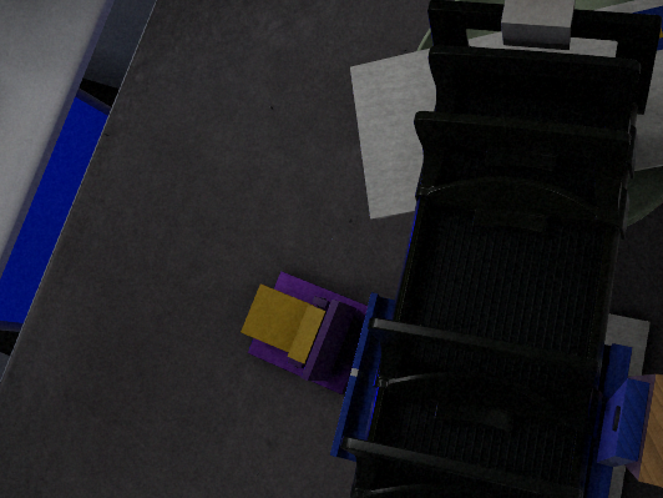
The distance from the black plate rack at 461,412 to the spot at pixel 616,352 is 8 cm.
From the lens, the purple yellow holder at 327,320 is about 55 cm away.
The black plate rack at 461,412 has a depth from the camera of 40 cm.
